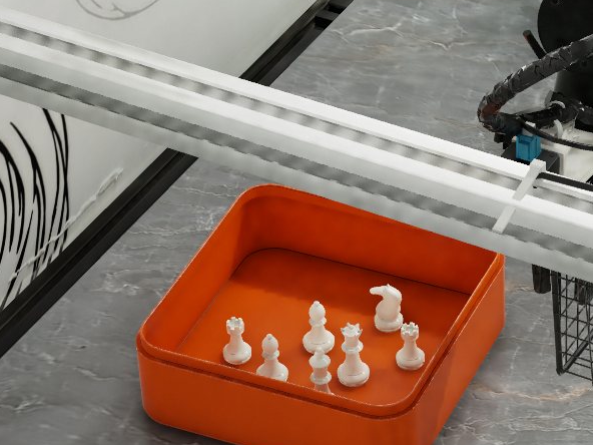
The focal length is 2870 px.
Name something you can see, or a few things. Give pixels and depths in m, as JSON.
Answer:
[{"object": "white chess rook", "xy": [408, 353], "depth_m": 1.804}, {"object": "white chess knight", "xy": [384, 319], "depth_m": 1.835}, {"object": "white chess bishop", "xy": [319, 312], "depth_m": 1.808}]

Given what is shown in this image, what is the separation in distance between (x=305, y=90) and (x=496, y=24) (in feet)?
0.52

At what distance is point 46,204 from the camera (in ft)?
6.47

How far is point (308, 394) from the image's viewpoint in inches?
67.56

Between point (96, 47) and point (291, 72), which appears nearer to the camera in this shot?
point (96, 47)

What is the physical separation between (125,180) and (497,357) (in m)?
0.36

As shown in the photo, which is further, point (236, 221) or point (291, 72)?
point (291, 72)

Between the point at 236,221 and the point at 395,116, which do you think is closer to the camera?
the point at 236,221

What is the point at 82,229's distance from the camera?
202.6 centimetres

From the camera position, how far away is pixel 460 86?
2.06m

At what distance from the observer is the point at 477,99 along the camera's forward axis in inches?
80.38

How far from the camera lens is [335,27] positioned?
83.55 inches

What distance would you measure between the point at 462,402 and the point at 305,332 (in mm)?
119

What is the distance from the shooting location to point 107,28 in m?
1.98

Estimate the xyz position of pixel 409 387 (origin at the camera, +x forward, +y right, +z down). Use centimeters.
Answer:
(179.5, 7.0, 10.3)

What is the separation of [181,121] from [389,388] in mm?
489

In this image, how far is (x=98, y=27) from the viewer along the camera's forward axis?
77.32 inches

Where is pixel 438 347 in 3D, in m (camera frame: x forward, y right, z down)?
(1.824, 0.090, 0.079)
